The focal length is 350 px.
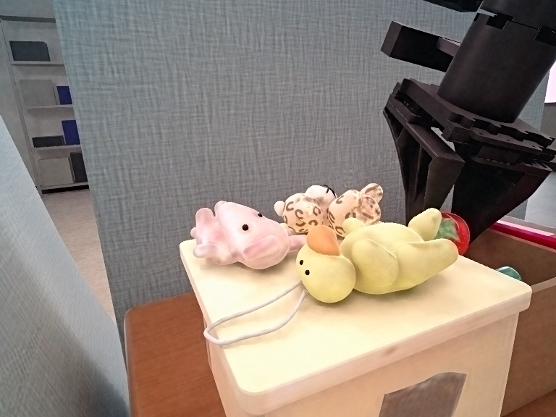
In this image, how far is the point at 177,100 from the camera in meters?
0.33

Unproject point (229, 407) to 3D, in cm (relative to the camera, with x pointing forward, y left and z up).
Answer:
(20.2, 2.9, -11.6)

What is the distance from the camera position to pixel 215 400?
23.2cm

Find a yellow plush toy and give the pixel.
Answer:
(375,249)

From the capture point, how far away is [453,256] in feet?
0.51

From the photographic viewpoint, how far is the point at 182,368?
0.26 meters

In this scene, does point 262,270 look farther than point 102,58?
No

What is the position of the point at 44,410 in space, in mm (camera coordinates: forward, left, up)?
(212, 143, -124)

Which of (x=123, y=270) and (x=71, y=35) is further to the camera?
(x=123, y=270)

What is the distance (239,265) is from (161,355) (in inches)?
5.31

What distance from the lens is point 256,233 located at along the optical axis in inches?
7.22

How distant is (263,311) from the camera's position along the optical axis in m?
0.15

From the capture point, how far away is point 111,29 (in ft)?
0.97

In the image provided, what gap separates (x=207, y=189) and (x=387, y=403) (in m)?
0.27

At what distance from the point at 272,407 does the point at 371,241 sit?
0.244 ft

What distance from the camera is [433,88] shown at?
265mm

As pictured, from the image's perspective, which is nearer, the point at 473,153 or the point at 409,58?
the point at 473,153

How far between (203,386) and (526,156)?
0.890 feet
